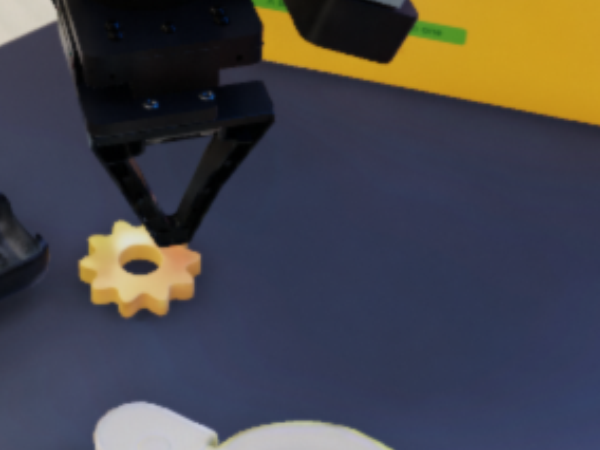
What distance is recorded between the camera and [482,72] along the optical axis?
2.475ft

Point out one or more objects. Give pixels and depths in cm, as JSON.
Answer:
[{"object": "orange gear", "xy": [134, 298], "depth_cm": 63.2}]

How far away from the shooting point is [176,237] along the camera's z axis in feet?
1.856

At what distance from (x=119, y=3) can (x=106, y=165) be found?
58 millimetres

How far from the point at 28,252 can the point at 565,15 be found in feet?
0.947

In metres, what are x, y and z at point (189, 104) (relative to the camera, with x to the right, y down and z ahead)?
(-0.039, -0.042, 0.503)

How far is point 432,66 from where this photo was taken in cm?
75.9

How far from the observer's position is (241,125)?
526 millimetres

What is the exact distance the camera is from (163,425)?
1.813 ft

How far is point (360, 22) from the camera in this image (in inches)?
21.08

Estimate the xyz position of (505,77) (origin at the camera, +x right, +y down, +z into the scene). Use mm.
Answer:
(106, -77, 753)

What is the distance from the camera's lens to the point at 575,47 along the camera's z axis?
28.81 inches

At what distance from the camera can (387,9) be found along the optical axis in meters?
0.536

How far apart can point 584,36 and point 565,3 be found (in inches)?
0.85
